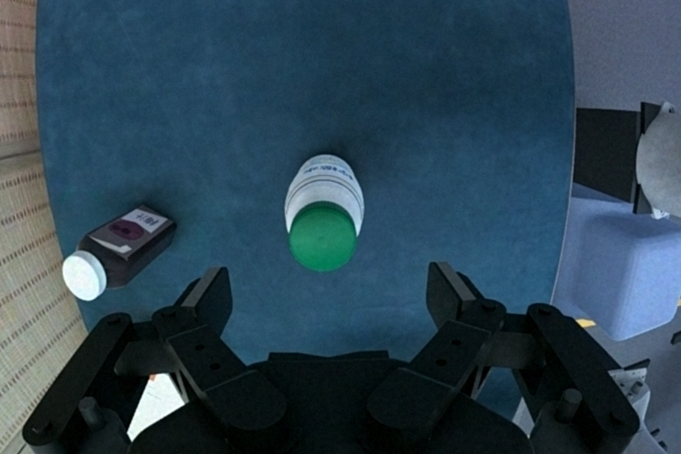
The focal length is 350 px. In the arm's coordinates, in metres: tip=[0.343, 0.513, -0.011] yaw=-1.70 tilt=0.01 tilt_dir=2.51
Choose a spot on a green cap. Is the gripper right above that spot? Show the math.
Green cap: pixel (311, 242)
Where the gripper would land: (328, 236)
Error right in the picture ~ -0.011 m
Error up in the picture ~ -0.003 m
Picture right, in the arm's axes = (cos(yaw), sin(yaw)) = (cos(-1.70), sin(-1.70)) = (-0.129, -0.992)
Picture up, in the arm's axes = (-sin(yaw), cos(yaw)) = (0.992, -0.129)
Move = error right * picture right + error up * picture up = -0.011 * (-0.129, -0.992) + (-0.003) * (0.992, -0.129) = (-0.002, 0.011) m
Target = tip + move = (0.343, 0.513) + (-0.002, 0.011) = (0.341, 0.524) m
Distance to move = sqrt((-0.002)**2 + 0.011**2) = 0.011 m
Lined up (within 0.02 m)? 0.011 < 0.02, so yes
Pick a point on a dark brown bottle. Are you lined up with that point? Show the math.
Dark brown bottle: pixel (122, 240)
Where the gripper would land: (328, 236)
Error right in the picture ~ -0.207 m
Error up in the picture ~ -0.033 m
Picture right, in the arm's axes = (cos(yaw), sin(yaw)) = (cos(-1.70), sin(-1.70)) = (-0.129, -0.992)
Picture up, in the arm's axes = (-sin(yaw), cos(yaw)) = (0.992, -0.129)
Move = error right * picture right + error up * picture up = -0.207 * (-0.129, -0.992) + (-0.033) * (0.992, -0.129) = (-0.006, 0.210) m
Target = tip + move = (0.343, 0.513) + (-0.006, 0.210) = (0.337, 0.723) m
Distance to move = sqrt((-0.006)**2 + 0.210**2) = 0.210 m
Lined up (within 0.02 m)? 0.210 >= 0.02, so no
